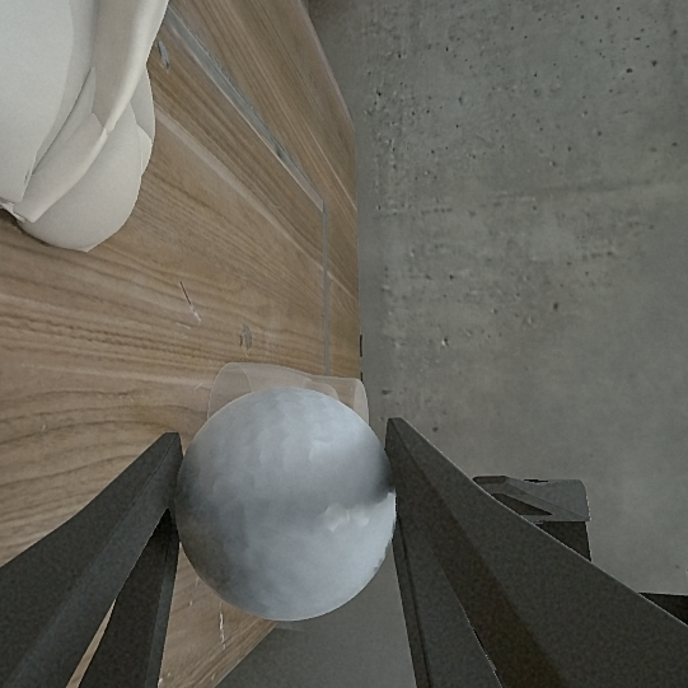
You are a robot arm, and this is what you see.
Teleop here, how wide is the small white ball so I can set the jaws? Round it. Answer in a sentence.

Side to side, the width of the small white ball is about 4 centimeters.

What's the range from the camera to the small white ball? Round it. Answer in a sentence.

From the lens, the small white ball is about 9 centimeters away.

